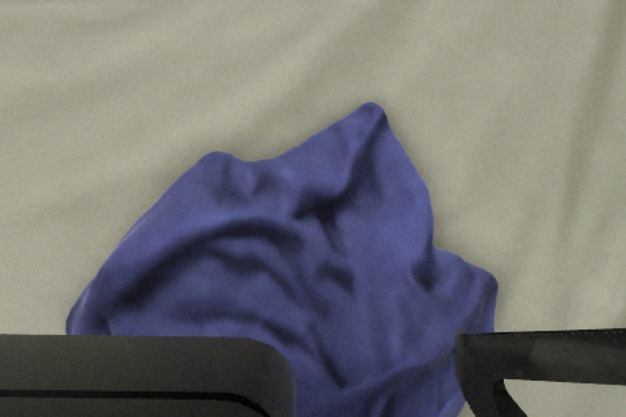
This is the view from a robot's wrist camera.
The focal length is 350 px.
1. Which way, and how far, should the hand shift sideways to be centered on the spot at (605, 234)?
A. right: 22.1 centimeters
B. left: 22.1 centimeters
A.
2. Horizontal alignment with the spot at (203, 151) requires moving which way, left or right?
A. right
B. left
B.
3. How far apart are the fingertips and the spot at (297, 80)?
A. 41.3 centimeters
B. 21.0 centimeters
B.
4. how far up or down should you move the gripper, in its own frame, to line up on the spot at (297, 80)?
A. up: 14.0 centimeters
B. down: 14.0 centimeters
A.
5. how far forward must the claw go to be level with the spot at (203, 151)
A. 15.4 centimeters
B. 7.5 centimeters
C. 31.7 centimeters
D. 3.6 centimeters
A.
